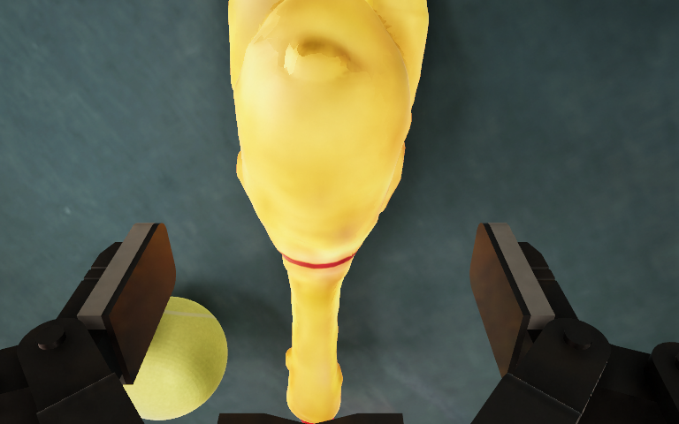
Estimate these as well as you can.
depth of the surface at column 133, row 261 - 0.12 m.
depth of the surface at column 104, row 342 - 0.10 m.
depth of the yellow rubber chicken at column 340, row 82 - 0.15 m.
